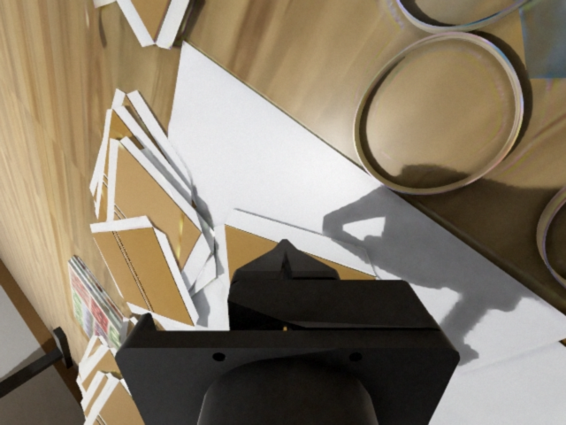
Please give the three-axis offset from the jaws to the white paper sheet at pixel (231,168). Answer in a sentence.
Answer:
The end effector reaches the white paper sheet at pixel (231,168) with its fingertips after moving 5.1cm to the left, 3.7cm up and 7.7cm forward.
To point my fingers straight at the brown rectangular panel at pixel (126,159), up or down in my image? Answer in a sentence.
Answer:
In image space, the end effector points at the brown rectangular panel at pixel (126,159) after moving up.
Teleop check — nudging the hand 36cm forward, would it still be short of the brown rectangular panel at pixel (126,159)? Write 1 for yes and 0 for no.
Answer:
0
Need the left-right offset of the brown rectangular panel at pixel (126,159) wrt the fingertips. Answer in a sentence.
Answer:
To be in line with the brown rectangular panel at pixel (126,159), the fingertips should slide 19.5cm to the left.
